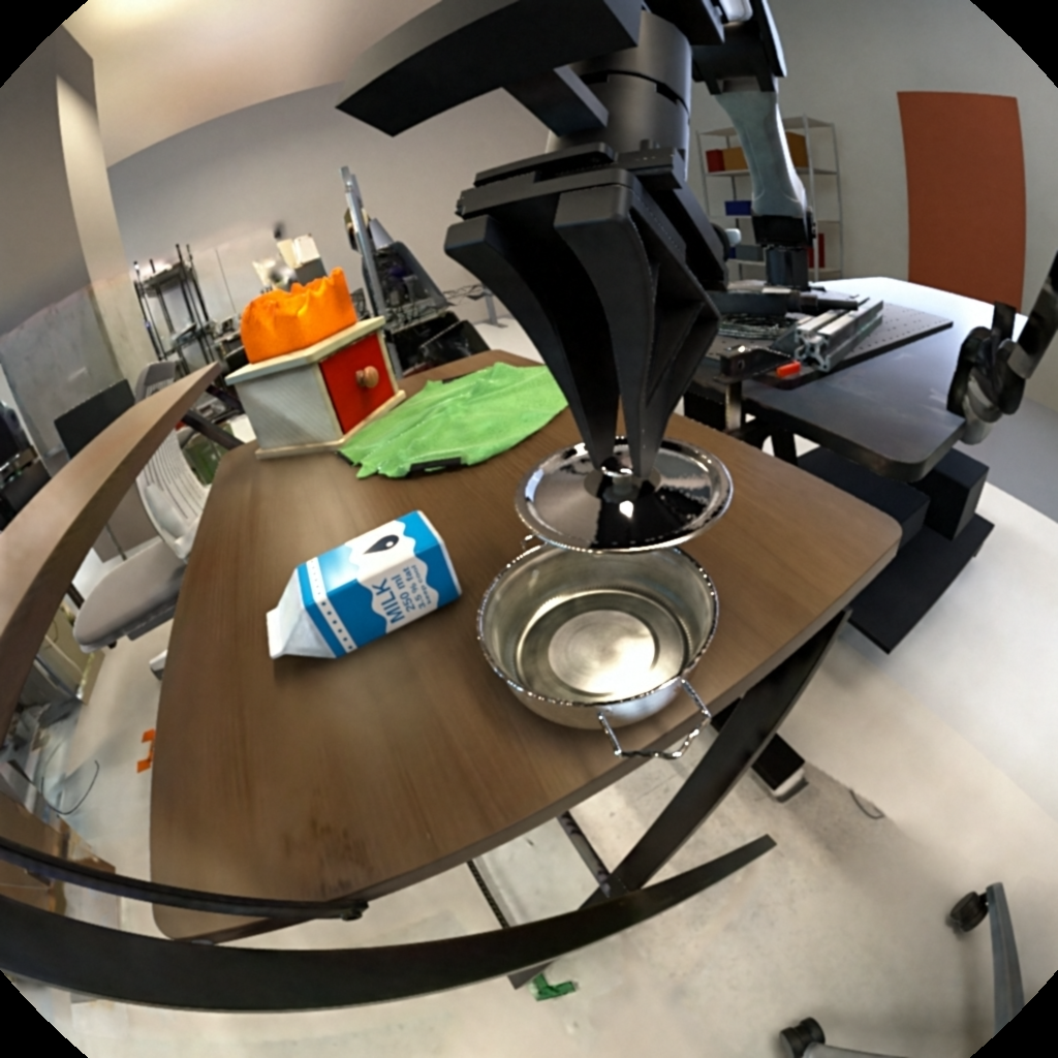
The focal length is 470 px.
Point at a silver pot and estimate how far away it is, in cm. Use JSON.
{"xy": [542, 628], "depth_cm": 22.4}
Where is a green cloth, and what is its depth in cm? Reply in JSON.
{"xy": [470, 401], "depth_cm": 50.6}
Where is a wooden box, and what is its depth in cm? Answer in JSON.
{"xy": [289, 409], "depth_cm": 46.2}
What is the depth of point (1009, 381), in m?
0.23
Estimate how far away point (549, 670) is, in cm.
20.3
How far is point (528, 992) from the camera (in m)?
0.50
